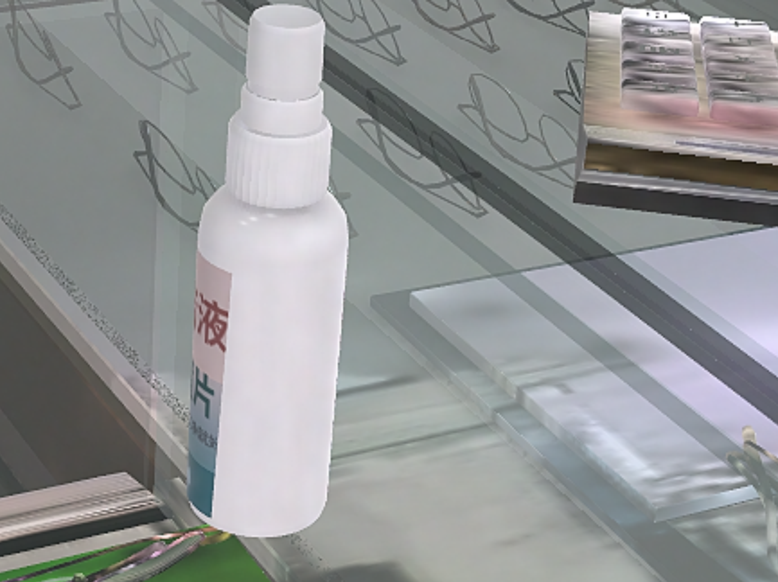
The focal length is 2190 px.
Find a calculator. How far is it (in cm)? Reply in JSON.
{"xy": [712, 117], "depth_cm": 63.9}
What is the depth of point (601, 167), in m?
0.56
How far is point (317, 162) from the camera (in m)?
0.44
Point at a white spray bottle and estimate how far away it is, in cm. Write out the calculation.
Position in the image: (265, 467)
Edges: (192, 357), (337, 367)
Span in the image = √((337 - 192)² + (367 - 357)²) = 145 px
Real span ≈ 3.1 cm
Depth = focal length × real span / span in the image = 2190 × 3.1 / 145 = 46.8 cm
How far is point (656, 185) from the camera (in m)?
0.59
